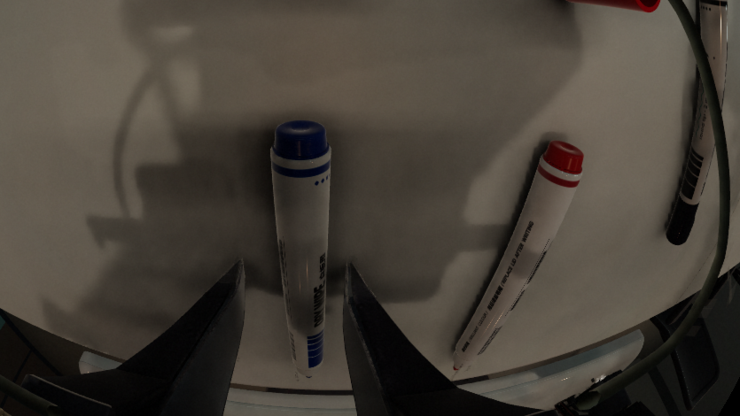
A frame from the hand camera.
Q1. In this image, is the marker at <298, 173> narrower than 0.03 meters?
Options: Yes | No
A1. Yes

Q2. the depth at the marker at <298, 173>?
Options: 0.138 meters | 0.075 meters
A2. 0.075 meters

